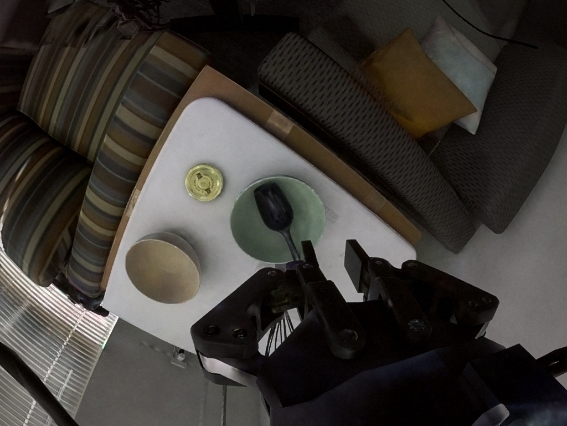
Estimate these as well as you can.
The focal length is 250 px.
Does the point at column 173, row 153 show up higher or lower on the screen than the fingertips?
Higher

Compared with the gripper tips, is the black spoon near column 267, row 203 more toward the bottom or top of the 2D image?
Top

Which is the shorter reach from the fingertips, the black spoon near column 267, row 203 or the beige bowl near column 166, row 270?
The black spoon

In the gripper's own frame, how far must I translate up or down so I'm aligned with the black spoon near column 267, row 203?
Down: 22 millimetres

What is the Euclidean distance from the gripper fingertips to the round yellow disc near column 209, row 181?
Approx. 288 millimetres

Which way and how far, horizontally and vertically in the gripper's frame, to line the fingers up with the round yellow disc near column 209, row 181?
Left: 152 millimetres / up: 18 millimetres

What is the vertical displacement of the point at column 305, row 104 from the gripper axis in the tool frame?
Up: 157 millimetres

